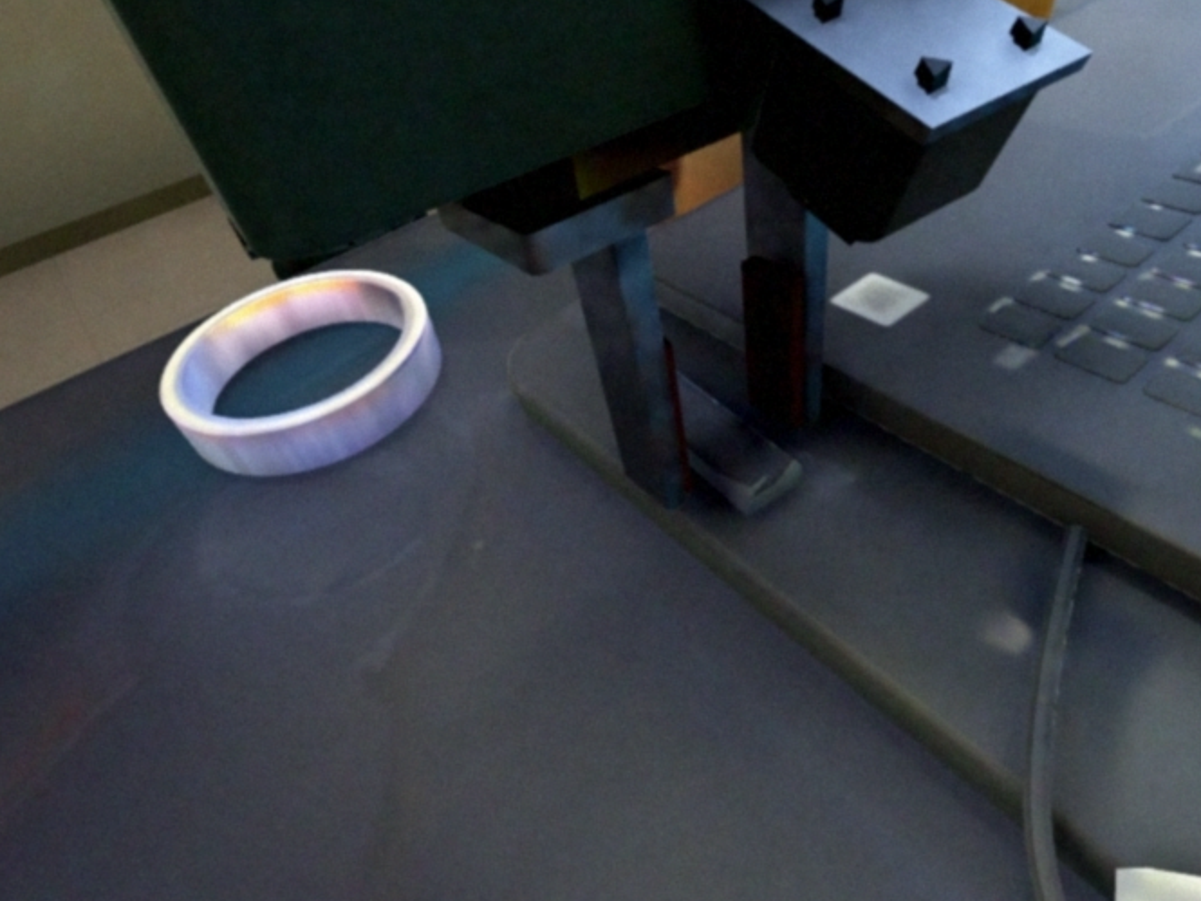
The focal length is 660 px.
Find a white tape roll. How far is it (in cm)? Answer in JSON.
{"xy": [241, 327], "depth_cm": 25.6}
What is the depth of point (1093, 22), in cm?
30.1
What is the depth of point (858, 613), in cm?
13.6
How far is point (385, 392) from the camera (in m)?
0.215
